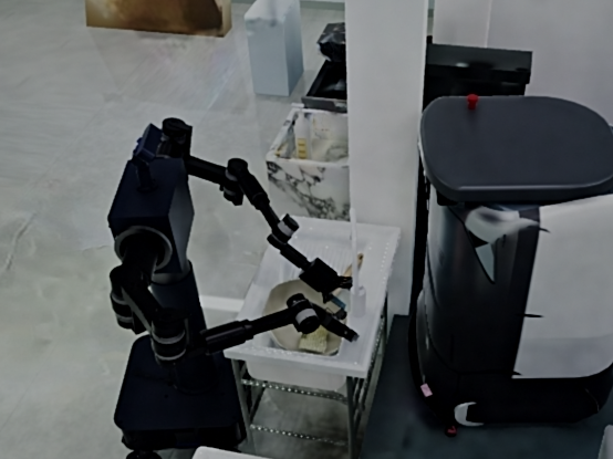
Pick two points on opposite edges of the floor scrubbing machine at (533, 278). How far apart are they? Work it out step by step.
True span ≈ 112.8 cm
Endpoints: (526, 422), (544, 96)
Span in the image = √((544 - 526)² + (422 - 96)²) = 326 px
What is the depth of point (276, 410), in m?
2.995
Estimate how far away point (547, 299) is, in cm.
217.4
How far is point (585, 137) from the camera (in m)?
2.130
